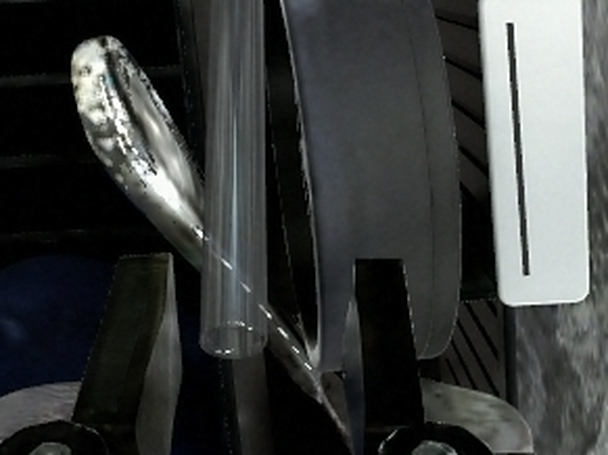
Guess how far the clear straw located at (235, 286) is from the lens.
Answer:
14.3 cm
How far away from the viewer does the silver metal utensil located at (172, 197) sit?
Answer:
14.8 cm
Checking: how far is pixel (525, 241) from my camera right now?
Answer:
17.2 cm
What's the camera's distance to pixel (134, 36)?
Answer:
34.6 cm
